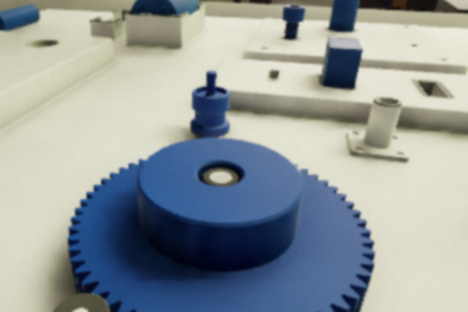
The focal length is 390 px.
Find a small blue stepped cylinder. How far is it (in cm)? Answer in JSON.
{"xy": [218, 104], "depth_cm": 13.4}
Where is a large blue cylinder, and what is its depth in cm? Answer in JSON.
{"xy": [159, 2], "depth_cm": 24.7}
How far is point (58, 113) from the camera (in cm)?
16.0
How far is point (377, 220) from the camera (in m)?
0.098
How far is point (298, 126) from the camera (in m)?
0.148
